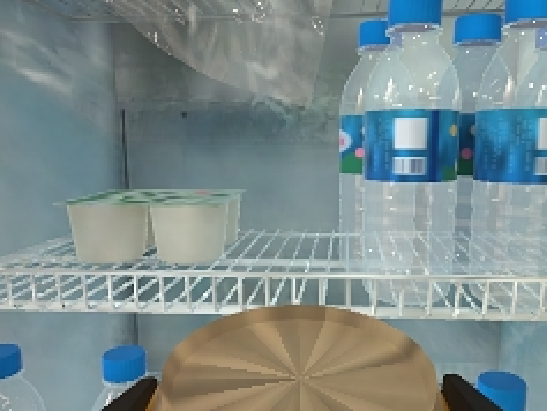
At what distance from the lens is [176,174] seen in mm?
719

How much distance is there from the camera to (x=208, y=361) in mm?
105

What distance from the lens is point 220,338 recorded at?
113mm

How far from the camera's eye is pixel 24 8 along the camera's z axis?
0.525 m

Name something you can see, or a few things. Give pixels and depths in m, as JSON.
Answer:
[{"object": "clear water bottle", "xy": [522, 142], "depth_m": 0.258}]

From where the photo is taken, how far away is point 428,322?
0.690 m
